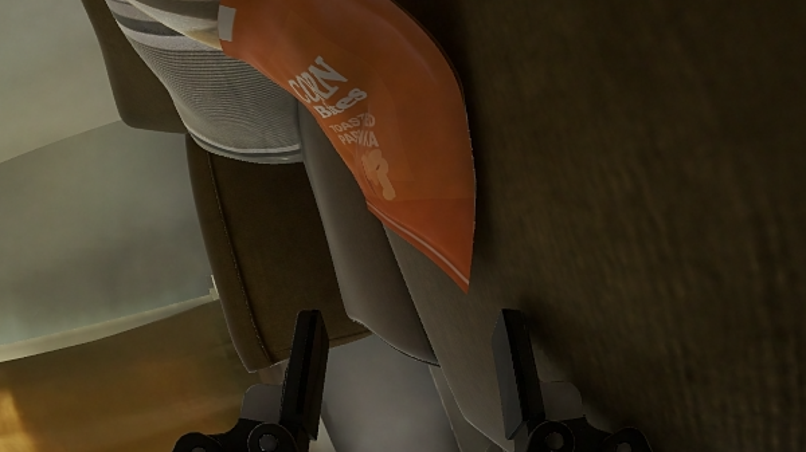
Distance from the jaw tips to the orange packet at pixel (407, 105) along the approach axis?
41 millimeters
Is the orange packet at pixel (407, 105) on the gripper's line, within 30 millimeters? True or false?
false
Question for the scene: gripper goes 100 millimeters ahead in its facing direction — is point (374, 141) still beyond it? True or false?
false
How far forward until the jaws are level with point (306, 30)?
47 millimeters
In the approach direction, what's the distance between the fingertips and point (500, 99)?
18 millimeters
